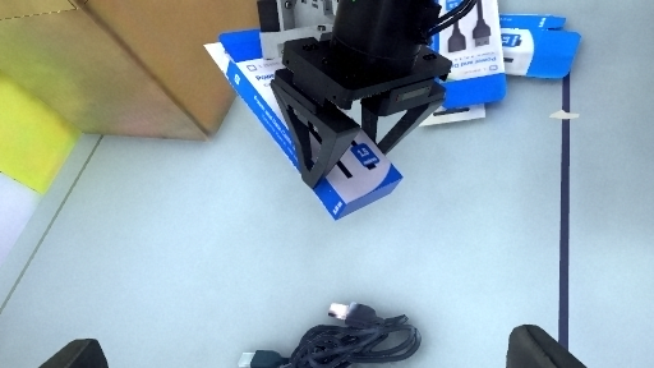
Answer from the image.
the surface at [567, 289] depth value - 13 inches.
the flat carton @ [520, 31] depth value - 19 inches.
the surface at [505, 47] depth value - 18 inches.
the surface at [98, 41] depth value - 18 inches.
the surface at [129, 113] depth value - 23 inches.
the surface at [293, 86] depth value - 11 inches.
